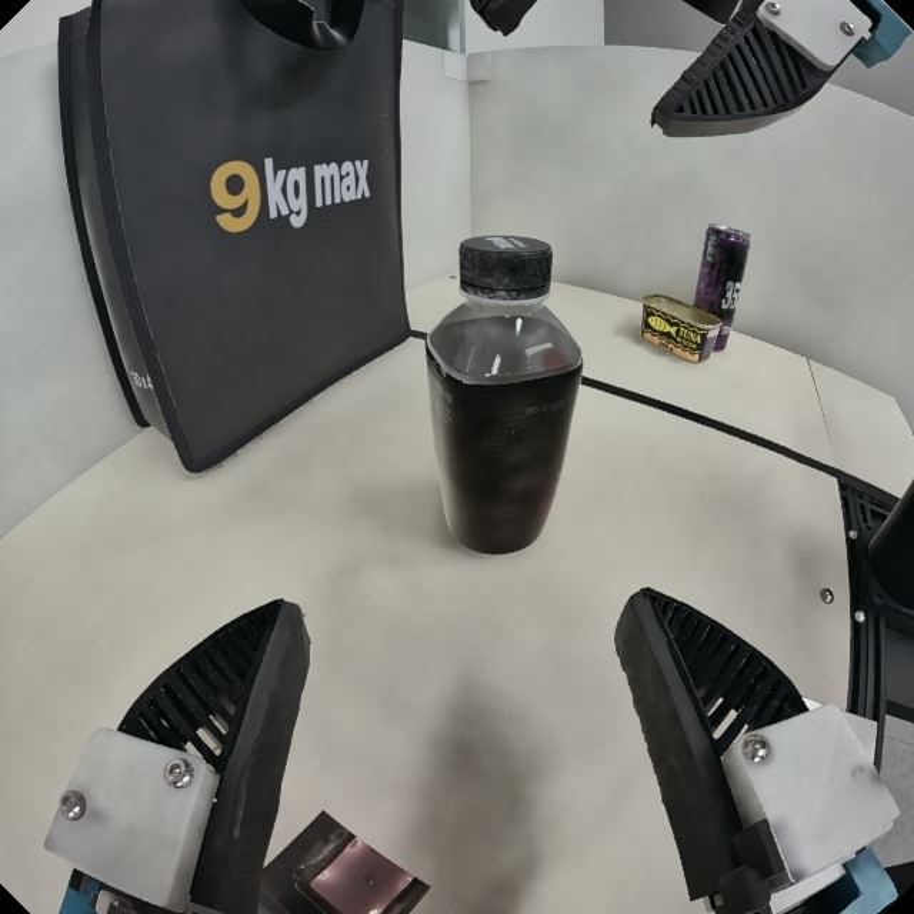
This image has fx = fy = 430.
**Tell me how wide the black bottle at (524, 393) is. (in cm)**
roughly 6.9 cm

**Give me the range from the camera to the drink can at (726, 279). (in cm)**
roughly 40.3 cm

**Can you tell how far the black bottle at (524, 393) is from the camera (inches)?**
roughly 6.8 in

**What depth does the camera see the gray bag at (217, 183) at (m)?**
roughly 0.207 m

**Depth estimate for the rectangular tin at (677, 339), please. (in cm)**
roughly 43.8 cm

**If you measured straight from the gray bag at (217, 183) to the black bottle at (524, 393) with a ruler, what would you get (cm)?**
roughly 23.7 cm

